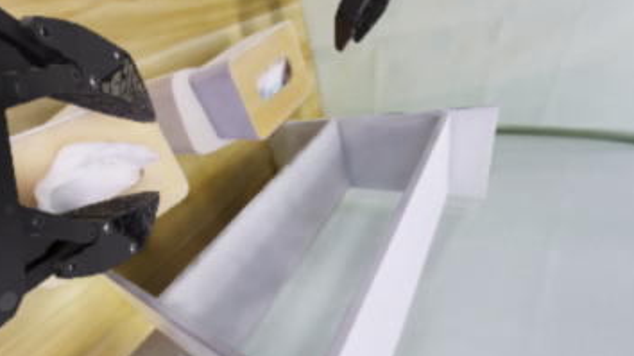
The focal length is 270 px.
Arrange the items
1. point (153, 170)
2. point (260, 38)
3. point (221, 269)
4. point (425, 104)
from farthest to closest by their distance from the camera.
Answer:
point (425, 104), point (260, 38), point (221, 269), point (153, 170)

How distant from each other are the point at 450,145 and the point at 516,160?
0.223m

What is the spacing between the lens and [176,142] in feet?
1.177

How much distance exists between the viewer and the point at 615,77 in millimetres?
534

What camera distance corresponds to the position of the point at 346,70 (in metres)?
0.726

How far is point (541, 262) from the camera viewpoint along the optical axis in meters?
0.402

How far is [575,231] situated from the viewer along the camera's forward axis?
17.08 inches

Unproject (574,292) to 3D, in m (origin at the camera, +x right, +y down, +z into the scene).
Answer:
(0.290, 0.139, 0.361)

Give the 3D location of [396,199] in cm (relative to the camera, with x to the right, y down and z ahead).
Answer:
(14.4, 4.9, 56.8)

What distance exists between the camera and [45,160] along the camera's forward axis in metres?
0.160

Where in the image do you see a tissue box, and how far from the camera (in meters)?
[226, 92], 0.320 meters

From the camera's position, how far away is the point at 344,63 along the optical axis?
28.33 inches

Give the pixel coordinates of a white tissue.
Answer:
[77, 158]

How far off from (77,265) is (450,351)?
0.374 m

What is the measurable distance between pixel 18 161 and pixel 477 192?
54.6 cm

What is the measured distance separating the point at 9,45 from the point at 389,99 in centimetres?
68.8

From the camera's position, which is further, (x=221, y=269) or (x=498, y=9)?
(x=498, y=9)

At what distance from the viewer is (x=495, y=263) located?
410 mm

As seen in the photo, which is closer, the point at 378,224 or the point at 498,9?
the point at 378,224
